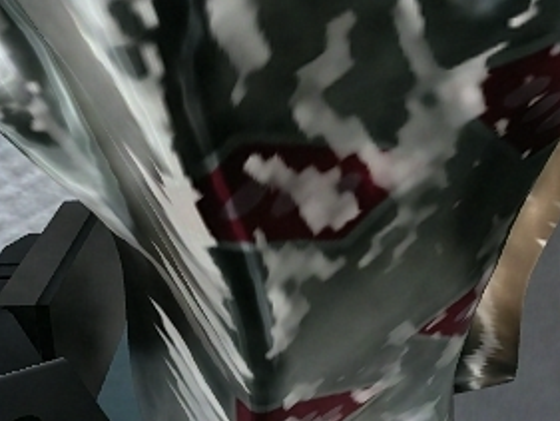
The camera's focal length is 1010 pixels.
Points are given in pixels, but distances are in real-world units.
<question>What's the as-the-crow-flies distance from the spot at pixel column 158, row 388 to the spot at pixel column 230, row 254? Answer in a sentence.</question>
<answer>Taking depth into account, the spot at pixel column 158, row 388 and the spot at pixel column 230, row 254 are 5.1 centimeters apart.</answer>
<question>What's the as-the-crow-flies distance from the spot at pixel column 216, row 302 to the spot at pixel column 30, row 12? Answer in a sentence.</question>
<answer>Taking depth into account, the spot at pixel column 216, row 302 and the spot at pixel column 30, row 12 are 3.3 centimeters apart.</answer>
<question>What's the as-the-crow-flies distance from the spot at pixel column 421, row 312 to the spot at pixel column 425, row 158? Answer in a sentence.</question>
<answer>Taking depth into account, the spot at pixel column 421, row 312 and the spot at pixel column 425, row 158 are 2.5 centimeters apart.</answer>
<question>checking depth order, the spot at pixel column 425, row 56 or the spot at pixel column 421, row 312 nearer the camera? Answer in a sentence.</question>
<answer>The nearer to the camera, of the spot at pixel column 425, row 56 and the spot at pixel column 421, row 312, is the spot at pixel column 425, row 56.</answer>
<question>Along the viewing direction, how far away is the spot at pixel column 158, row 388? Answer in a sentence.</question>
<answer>The estimated depth of the spot at pixel column 158, row 388 from the camera is 14.1 centimeters.</answer>
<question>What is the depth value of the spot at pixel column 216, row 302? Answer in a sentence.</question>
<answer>The camera depth at the spot at pixel column 216, row 302 is 10.4 centimeters.</answer>
